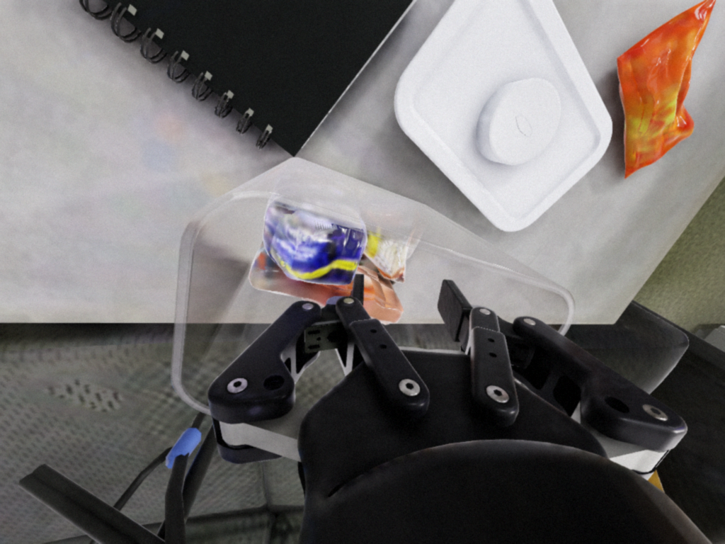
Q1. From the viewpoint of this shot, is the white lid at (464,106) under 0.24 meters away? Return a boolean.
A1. true

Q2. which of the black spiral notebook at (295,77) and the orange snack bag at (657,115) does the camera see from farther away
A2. the orange snack bag

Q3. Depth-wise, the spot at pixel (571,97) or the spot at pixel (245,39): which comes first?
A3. the spot at pixel (245,39)

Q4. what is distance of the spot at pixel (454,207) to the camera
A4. 0.247 meters

